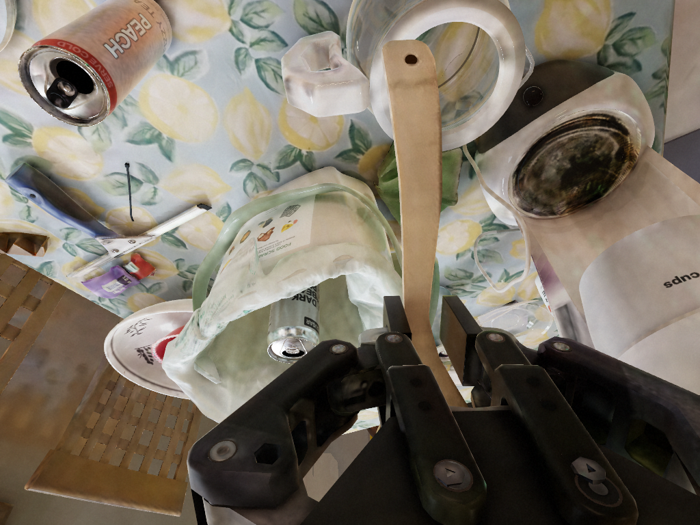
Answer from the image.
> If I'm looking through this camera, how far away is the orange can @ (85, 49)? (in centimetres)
roughly 25.2 centimetres
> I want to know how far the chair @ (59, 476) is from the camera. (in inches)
roughly 35.6 inches
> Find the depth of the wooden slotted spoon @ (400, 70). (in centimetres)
roughly 19.3 centimetres
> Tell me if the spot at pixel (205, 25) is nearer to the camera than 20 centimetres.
no
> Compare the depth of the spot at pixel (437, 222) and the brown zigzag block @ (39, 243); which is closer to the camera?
the spot at pixel (437, 222)
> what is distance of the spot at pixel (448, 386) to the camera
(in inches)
roughly 6.6 inches
